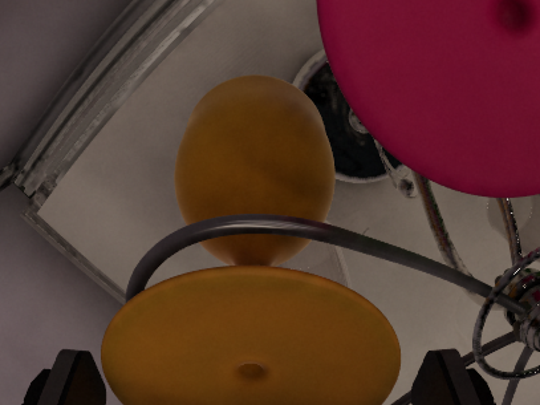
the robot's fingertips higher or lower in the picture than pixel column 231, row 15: lower
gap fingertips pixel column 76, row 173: 41 cm
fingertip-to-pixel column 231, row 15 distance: 35 cm
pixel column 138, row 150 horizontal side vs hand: left
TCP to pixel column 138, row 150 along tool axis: 34 cm
